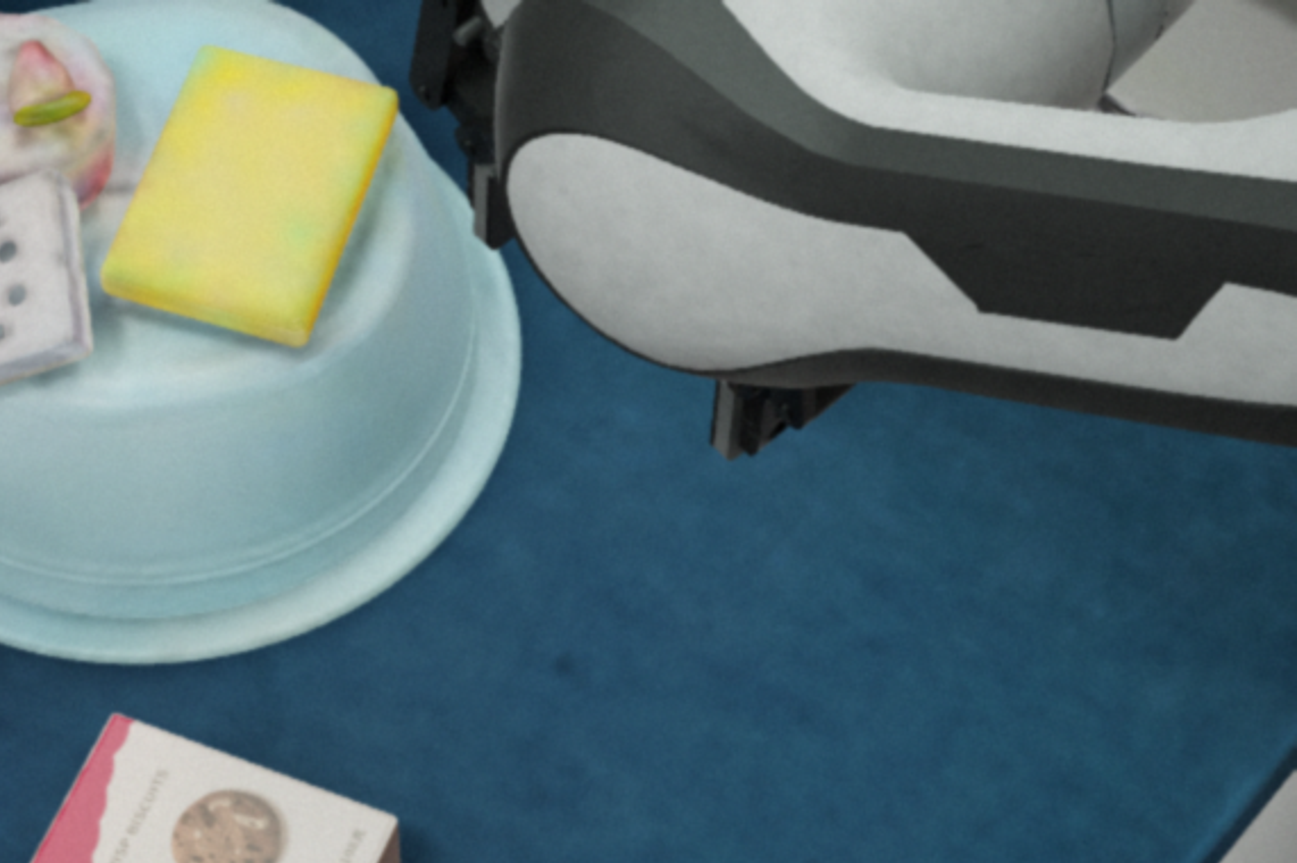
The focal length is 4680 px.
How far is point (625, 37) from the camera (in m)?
0.941
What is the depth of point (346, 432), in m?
1.539
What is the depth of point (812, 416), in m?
1.198
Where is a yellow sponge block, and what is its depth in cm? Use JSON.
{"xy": [241, 148], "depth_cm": 154.3}
